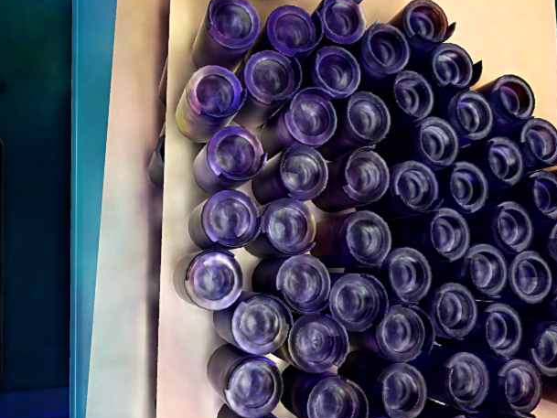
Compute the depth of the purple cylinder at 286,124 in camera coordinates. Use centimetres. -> 26.2 centimeters
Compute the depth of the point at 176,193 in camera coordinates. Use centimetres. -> 28.2 centimeters
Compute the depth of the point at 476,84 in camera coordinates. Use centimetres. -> 36.2 centimeters
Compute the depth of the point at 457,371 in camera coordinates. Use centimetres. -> 28.5 centimeters
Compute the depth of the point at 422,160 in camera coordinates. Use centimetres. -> 28.6 centimeters
